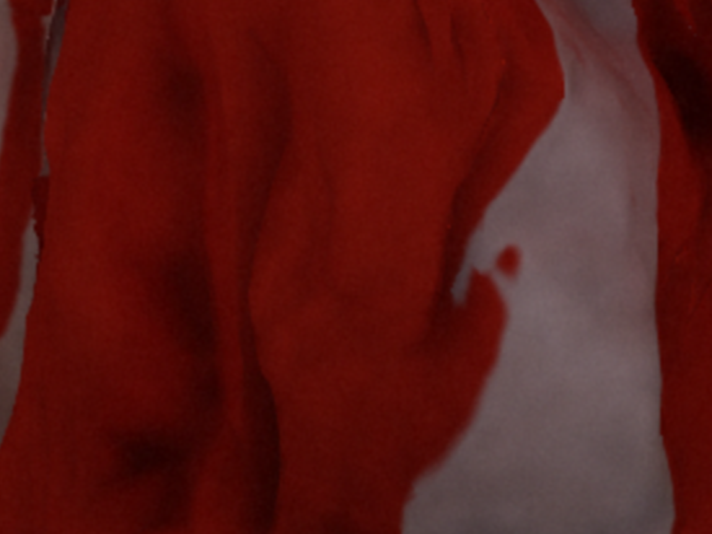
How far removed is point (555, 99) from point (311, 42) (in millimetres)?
28

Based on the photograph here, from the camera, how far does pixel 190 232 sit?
0.18 m

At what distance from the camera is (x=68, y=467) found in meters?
0.19

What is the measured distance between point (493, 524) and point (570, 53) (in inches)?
2.11

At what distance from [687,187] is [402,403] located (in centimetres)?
4.7

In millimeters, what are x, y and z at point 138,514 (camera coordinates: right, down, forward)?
(-28, 32, 183)

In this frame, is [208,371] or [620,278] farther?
[208,371]

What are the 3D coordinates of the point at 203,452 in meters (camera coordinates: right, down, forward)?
(-0.020, 0.024, 0.184)

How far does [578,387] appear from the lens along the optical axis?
0.504 ft

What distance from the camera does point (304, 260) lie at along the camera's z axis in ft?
0.50

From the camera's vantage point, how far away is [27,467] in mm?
202

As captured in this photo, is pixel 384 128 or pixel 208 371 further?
pixel 208 371

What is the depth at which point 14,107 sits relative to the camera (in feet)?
0.72

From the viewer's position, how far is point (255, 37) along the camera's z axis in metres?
0.16

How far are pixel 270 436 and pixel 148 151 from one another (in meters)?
0.04

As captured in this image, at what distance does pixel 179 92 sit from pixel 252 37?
23 millimetres

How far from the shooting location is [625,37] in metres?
0.18

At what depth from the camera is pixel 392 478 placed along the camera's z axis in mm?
155

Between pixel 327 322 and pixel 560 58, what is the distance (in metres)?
0.04

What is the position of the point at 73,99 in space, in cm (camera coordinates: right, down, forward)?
(-3.7, -2.2, 18.7)
